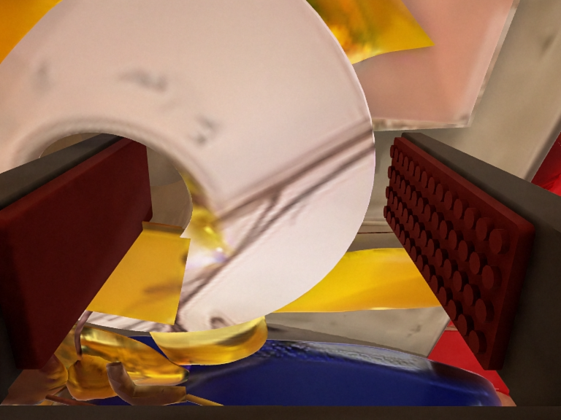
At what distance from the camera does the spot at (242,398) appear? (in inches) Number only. 6.4
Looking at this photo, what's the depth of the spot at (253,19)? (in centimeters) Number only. 6.7
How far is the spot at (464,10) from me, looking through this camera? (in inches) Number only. 3.6
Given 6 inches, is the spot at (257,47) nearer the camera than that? Yes
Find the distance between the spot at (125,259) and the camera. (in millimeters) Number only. 102
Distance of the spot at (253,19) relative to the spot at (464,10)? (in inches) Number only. 2.0
